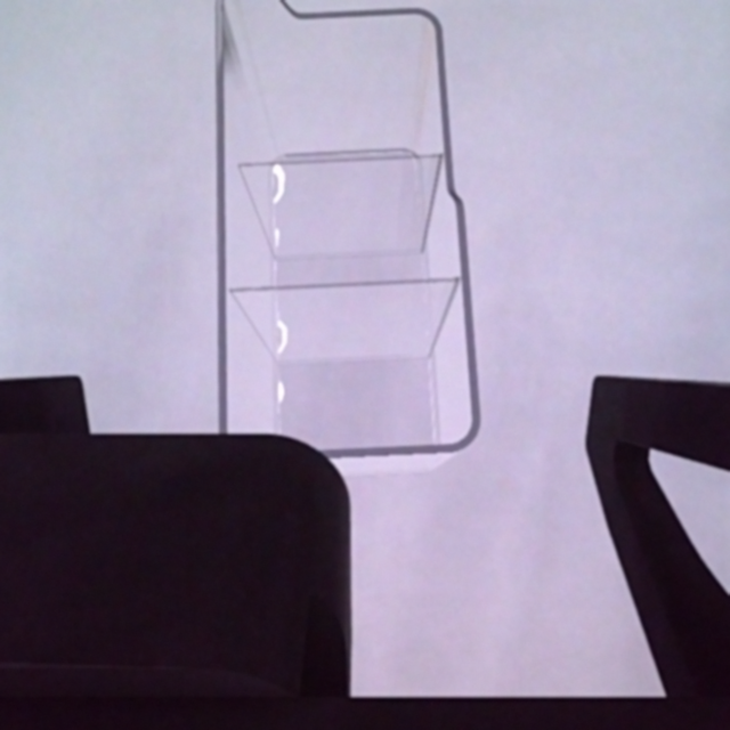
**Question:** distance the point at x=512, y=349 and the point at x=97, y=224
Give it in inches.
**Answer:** About 6.6in, straight-line.

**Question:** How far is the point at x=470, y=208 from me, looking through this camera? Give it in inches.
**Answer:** Roughly 11.5in.

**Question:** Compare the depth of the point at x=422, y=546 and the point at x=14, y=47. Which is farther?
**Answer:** The more distant is the point at x=14, y=47.

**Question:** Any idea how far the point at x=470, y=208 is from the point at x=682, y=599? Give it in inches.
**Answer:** About 8.3in apart.

